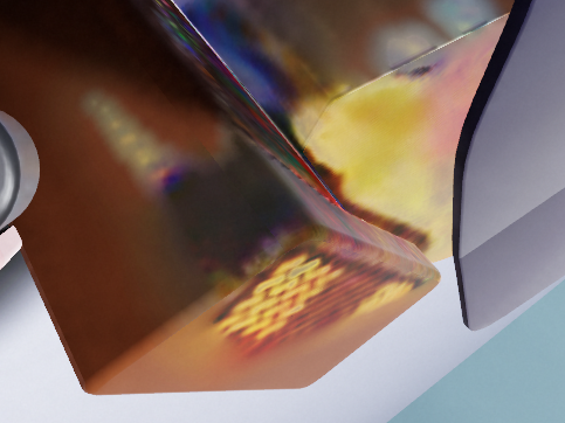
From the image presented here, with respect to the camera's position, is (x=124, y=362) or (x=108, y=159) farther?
(x=108, y=159)

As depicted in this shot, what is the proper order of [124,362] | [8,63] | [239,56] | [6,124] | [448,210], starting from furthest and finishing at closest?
[448,210] > [8,63] > [239,56] > [124,362] > [6,124]

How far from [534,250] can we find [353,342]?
0.94 m

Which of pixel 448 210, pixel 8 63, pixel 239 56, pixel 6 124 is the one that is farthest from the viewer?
pixel 448 210

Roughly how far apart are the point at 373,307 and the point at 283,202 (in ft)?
1.00

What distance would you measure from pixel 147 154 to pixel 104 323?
0.15m

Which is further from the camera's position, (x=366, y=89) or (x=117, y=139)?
(x=117, y=139)

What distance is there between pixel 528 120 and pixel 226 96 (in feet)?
2.55

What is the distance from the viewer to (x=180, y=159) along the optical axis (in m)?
0.72

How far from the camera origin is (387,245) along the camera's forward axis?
878 millimetres

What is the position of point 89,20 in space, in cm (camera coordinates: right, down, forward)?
(-18.8, -18.6, 81.3)

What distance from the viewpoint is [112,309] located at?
2.212ft

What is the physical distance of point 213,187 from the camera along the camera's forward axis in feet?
2.31

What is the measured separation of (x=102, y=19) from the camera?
81.0 cm

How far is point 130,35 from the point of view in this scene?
0.80 metres

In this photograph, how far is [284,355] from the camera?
0.90 m

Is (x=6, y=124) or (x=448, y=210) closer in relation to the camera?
(x=6, y=124)

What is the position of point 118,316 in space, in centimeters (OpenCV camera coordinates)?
(-13.1, 8.4, 67.0)

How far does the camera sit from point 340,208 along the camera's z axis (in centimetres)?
83.5

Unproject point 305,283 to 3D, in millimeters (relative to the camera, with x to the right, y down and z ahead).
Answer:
(21, 64, 758)

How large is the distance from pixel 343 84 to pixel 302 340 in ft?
1.09

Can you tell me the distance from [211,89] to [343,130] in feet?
0.53

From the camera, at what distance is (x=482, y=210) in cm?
7.9
